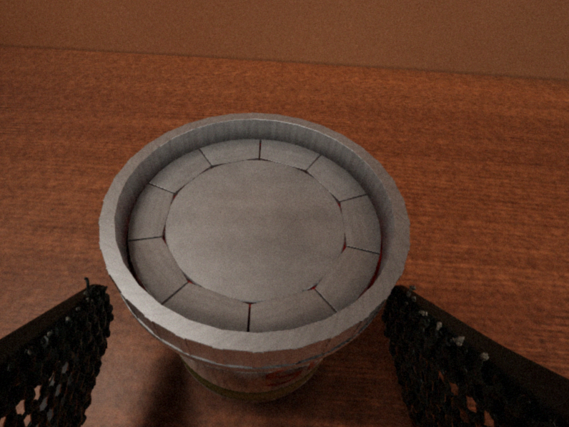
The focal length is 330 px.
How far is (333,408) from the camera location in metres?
0.118

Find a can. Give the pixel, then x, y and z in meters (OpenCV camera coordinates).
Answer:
(222,258), at (-0.015, 0.011, 0.079)

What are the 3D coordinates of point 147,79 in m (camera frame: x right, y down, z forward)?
(-0.105, -0.102, 0.249)

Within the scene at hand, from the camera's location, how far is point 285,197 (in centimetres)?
9.3

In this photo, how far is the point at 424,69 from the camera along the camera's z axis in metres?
0.285

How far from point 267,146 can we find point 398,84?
0.673 ft

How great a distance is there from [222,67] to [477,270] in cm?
22.7

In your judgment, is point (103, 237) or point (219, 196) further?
point (219, 196)

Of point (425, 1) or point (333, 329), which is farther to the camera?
point (425, 1)

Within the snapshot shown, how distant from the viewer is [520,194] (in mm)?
198

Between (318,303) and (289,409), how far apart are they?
0.215 feet

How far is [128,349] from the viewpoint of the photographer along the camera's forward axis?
123mm

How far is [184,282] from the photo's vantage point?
7.3 cm

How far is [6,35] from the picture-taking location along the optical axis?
260mm

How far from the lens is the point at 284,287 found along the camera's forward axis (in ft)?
0.247

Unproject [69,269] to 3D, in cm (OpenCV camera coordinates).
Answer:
(-9.6, 2.5, 14.2)

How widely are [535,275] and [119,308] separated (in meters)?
0.186

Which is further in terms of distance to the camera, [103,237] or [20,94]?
[20,94]
